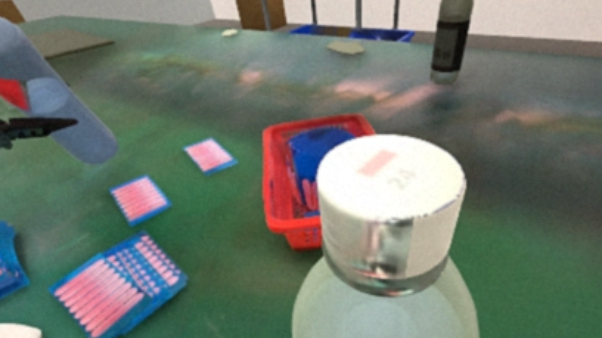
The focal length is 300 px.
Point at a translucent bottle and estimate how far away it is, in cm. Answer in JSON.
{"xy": [3, 42], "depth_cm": 29.0}
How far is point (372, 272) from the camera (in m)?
0.064
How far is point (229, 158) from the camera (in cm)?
50.0
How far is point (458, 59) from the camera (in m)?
0.639
